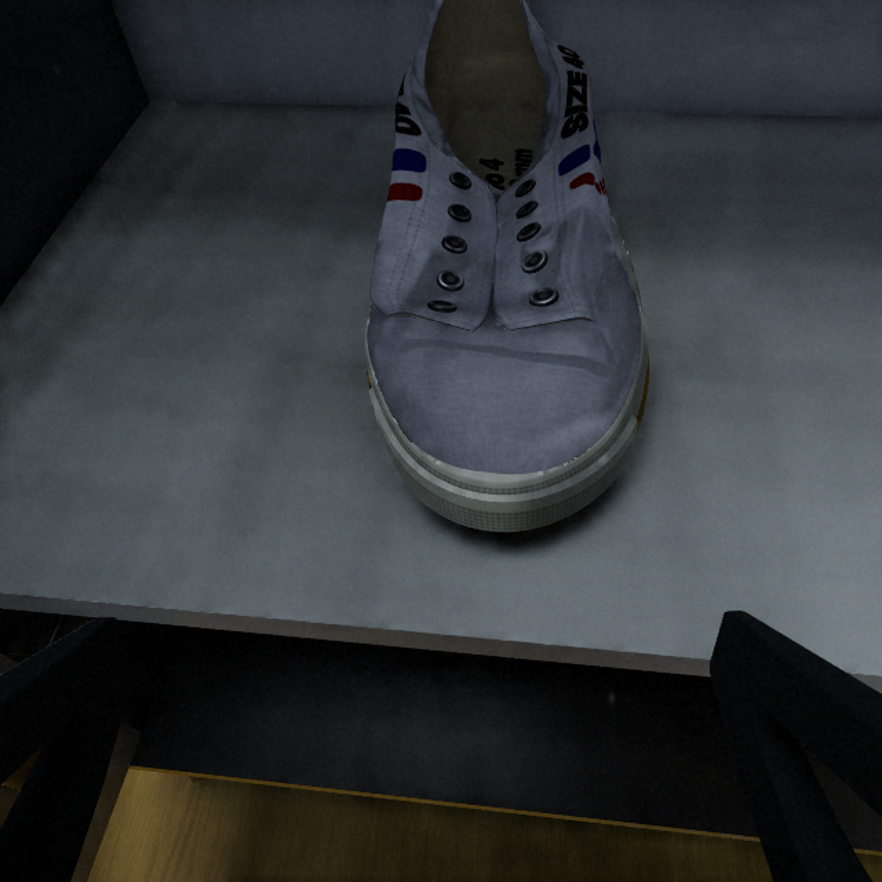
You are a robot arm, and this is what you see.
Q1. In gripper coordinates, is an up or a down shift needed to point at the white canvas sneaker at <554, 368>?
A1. up

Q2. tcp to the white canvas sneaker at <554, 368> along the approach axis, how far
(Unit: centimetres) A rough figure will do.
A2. 9cm

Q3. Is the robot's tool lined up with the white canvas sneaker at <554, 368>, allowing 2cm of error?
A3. nope

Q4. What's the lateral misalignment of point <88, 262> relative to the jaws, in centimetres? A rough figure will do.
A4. left 15cm

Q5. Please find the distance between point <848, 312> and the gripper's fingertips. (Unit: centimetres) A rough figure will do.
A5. 24cm

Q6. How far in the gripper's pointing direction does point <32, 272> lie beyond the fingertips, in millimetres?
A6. 212mm

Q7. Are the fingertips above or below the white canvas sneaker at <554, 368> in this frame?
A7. below

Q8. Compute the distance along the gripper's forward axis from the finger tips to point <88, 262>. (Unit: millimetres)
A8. 216mm

